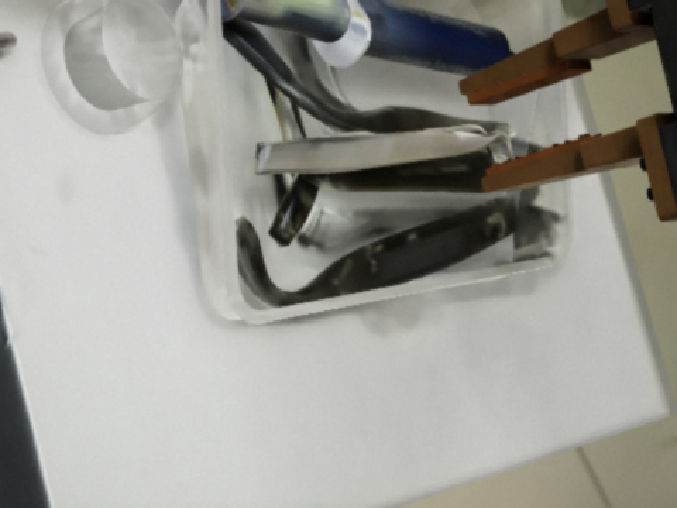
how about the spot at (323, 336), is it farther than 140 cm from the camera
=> no
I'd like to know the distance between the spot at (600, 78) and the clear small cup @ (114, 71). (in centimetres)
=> Around 186.8 cm.
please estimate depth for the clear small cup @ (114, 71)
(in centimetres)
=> Close to 65.8 cm.
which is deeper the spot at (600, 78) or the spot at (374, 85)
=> The spot at (600, 78), I'd say.
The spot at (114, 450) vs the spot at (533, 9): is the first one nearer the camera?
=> yes
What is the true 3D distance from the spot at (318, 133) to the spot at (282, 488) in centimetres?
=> I'd say 10.8 cm.
